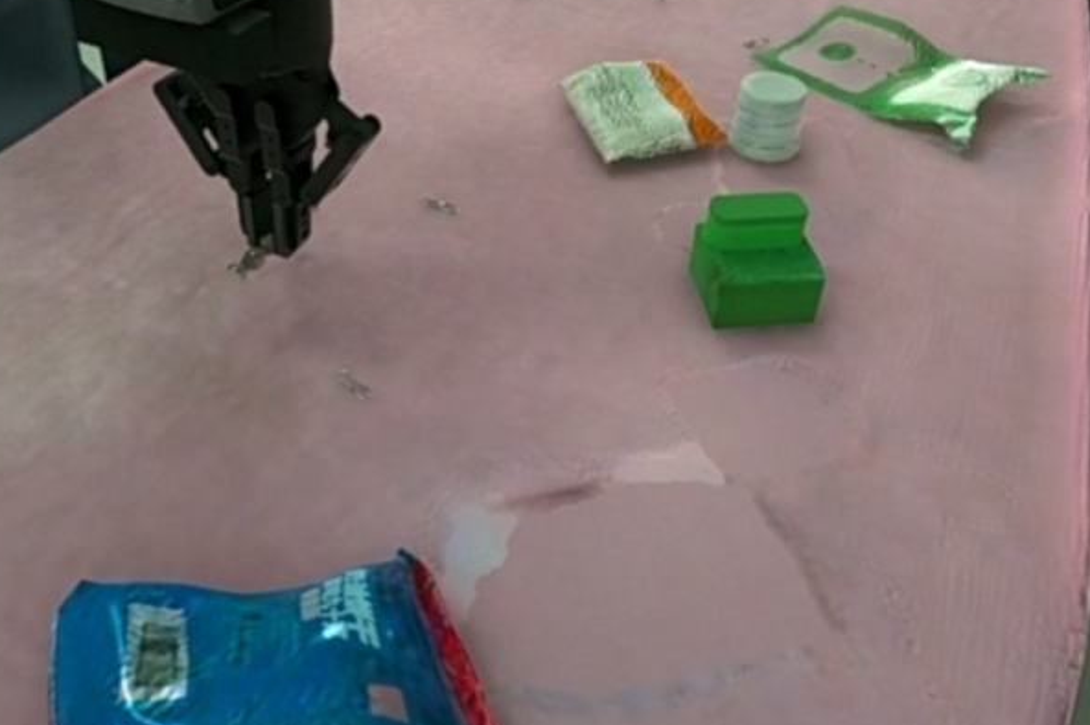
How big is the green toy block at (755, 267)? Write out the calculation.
True size ~ 8.1 cm
Edge pixels: (750, 193), (760, 325)
Size in pixels = sqrt((760 - 750)**2 + (325 - 193)**2) = 132 px
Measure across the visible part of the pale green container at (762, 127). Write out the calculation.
True size ~ 5.0 cm
Edge pixels: (733, 123), (800, 132)
Size in pixels = sqrt((800 - 733)**2 + (132 - 123)**2) = 68 px
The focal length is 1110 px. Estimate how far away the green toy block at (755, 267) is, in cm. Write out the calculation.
Depth = focal length * true size / size in pixels = 1110 * 8.1 / 132 = 68.1 cm
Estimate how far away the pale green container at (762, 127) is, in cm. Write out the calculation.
Depth = focal length * true size / size in pixels = 1110 * 5.0 / 68 = 81.6 cm
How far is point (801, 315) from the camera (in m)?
0.678
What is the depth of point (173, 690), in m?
0.408
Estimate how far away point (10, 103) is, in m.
1.041
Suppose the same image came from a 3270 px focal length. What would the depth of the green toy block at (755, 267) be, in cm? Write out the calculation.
Depth = focal length * true size / size in pixels = 3270 * 8.1 / 132 = 200.7 cm
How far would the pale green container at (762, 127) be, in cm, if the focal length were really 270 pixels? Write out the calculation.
Depth = focal length * true size / size in pixels = 270 * 5.0 / 68 = 19.9 cm
